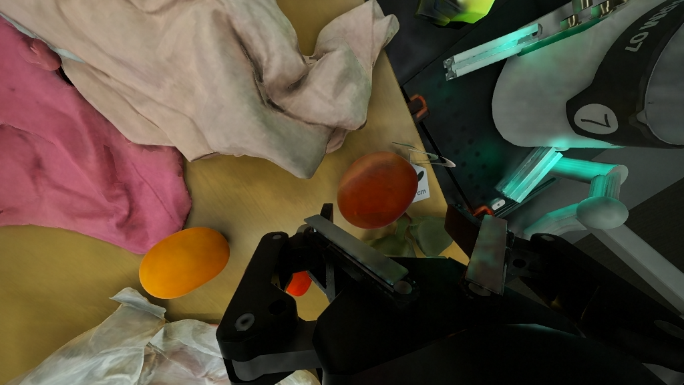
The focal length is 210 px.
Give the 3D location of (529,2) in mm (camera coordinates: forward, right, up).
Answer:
(264, 238, 241)

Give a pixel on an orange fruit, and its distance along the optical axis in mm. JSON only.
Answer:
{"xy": [200, 252], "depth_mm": 199}

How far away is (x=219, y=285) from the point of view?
27.9cm

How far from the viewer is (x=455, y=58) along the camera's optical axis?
0.837ft

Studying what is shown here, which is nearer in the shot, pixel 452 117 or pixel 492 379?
pixel 492 379

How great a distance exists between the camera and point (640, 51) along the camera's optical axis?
0.162 m

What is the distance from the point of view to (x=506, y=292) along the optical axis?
0.249ft

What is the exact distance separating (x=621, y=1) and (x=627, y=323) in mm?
349

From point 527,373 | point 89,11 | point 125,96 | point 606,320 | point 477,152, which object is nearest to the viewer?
point 527,373

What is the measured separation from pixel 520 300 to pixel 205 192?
0.276 m

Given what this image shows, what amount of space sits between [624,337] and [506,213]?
0.359 m

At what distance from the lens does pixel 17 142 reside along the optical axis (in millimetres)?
195

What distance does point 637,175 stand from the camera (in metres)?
0.376

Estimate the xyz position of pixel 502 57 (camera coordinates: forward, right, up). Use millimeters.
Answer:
(259, 200, 167)

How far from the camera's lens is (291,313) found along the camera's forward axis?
6.7 centimetres

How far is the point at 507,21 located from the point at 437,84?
11.2 centimetres

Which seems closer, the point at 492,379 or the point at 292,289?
the point at 492,379

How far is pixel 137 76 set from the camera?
0.486ft
